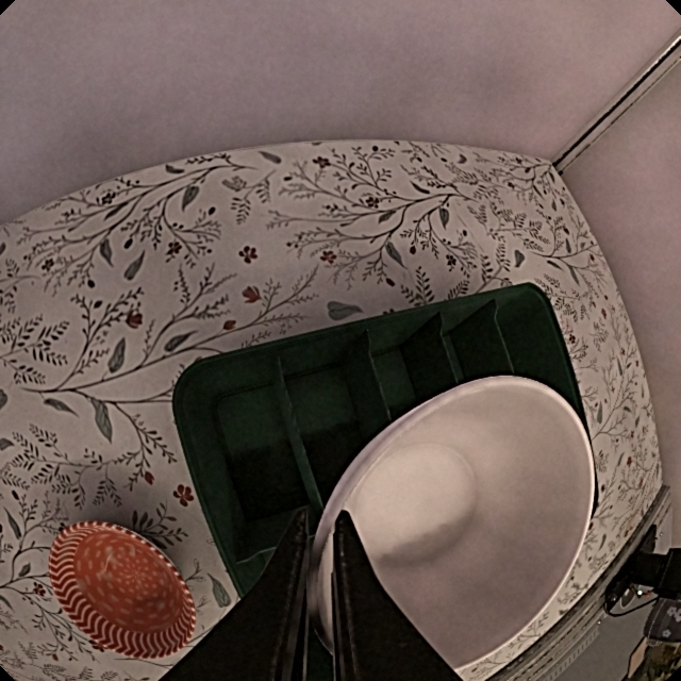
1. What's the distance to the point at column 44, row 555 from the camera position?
15.7 cm
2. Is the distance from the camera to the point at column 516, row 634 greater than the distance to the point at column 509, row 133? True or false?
False
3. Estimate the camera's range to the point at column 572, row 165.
48.3 cm
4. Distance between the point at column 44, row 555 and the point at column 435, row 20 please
62.9 cm
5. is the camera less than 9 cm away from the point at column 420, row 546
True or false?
False
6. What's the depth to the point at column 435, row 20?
19.9 cm
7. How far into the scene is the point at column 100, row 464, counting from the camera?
20.2 cm
